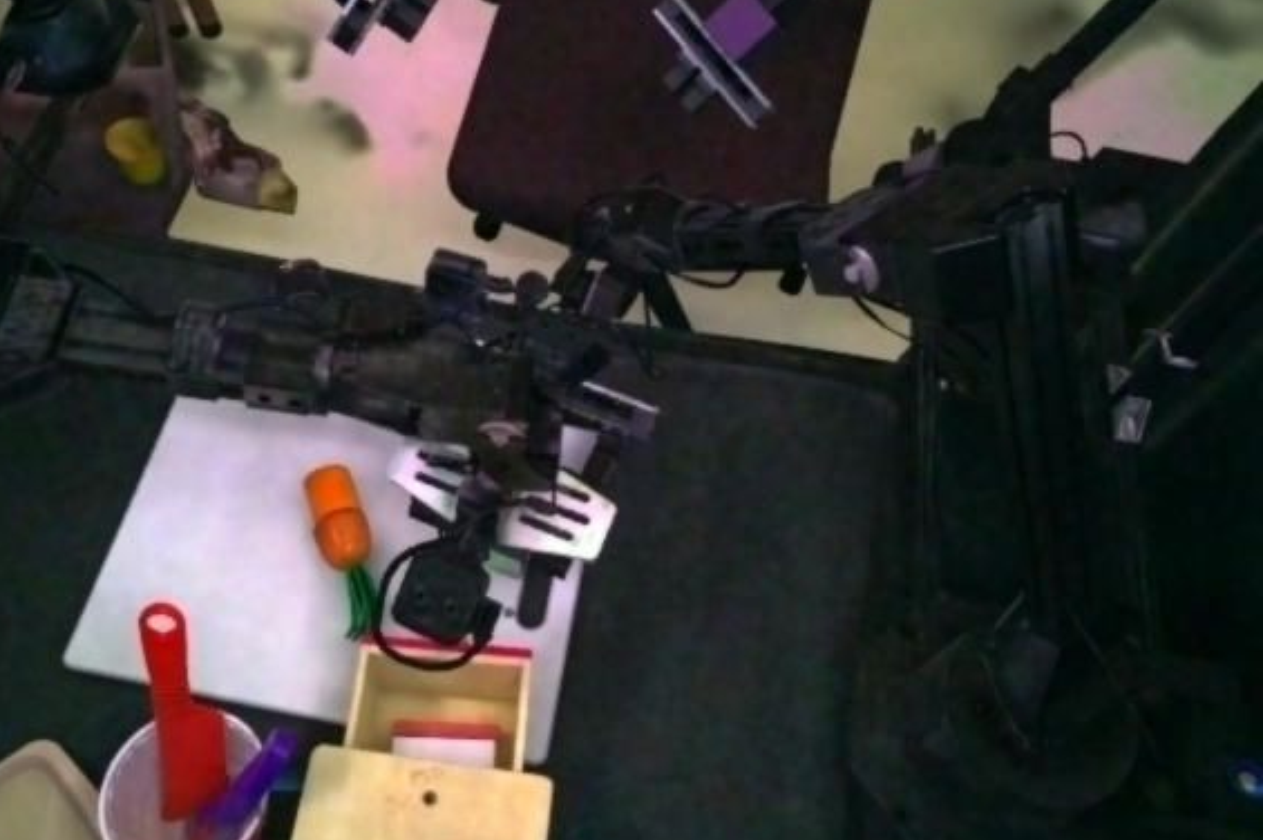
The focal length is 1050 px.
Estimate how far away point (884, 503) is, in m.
0.877
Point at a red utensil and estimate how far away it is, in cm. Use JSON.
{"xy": [184, 745], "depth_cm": 65.7}
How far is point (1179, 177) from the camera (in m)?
1.031
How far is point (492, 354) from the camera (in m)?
0.583
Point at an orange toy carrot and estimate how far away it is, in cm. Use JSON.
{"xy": [345, 530], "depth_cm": 78.7}
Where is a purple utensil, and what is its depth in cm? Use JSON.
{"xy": [220, 812], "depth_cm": 63.2}
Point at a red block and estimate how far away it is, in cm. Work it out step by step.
Location: (459, 733)
Edges: (391, 730), (500, 736)
Apparent size = √((500 − 391)² + (736 − 730)²) = 109 px
True size ≈ 7.5 cm
Depth = focal length × true size ÷ apparent size = 1050 × 7.5 ÷ 109 = 72.2 cm
